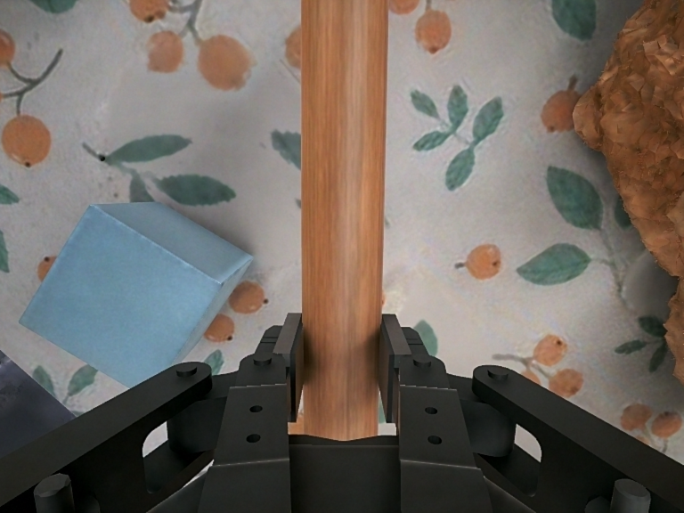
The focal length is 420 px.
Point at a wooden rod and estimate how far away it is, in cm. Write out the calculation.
Position in the image: (339, 413)
Opposite edges: (301, 220), (383, 220)
Size in the image = 383 - 301 = 82 px
Real size ≈ 2.6 cm
Distance = focal length * real size / size in the image = 420 * 2.6 / 82 = 13.3 cm
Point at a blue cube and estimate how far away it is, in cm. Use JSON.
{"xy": [136, 272], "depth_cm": 19.0}
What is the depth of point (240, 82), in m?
0.240
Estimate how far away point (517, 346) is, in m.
0.278
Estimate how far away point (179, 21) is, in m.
0.232
